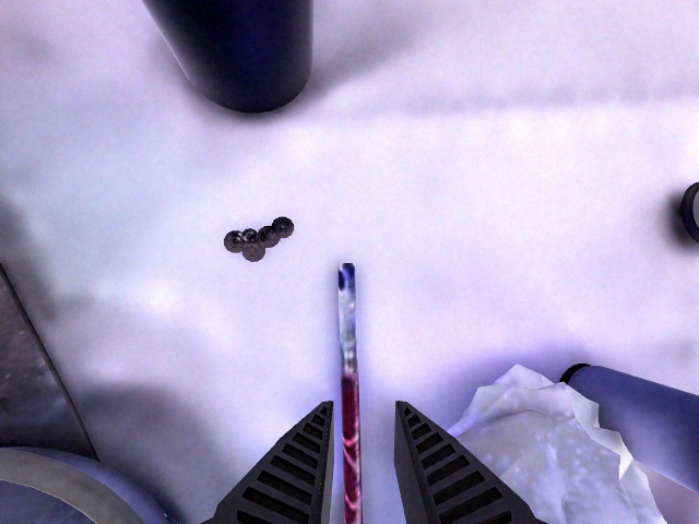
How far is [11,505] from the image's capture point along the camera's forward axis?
98 millimetres

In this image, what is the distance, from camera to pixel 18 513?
0.10 metres

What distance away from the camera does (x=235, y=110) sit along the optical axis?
12.1 cm

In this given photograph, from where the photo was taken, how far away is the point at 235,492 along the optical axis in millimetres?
66

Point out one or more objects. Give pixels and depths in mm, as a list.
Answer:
- pen (345,297): 120 mm

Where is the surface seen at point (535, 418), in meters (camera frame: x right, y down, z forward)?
(0.077, 0.065, 0.108)

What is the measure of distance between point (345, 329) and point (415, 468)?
2.26 inches

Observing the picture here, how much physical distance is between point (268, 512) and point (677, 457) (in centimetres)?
14.7

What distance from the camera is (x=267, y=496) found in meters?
0.07

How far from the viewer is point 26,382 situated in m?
0.10

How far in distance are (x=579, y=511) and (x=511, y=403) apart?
0.165ft

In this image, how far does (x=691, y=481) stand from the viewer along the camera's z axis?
95 millimetres

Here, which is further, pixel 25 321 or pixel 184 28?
pixel 25 321

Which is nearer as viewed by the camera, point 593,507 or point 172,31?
point 172,31

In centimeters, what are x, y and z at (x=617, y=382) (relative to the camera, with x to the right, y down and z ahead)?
(12.8, 5.8, 12.4)

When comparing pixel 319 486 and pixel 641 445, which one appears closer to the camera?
pixel 319 486

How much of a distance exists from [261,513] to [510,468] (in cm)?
9.7

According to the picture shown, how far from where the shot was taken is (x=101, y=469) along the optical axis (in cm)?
9.7
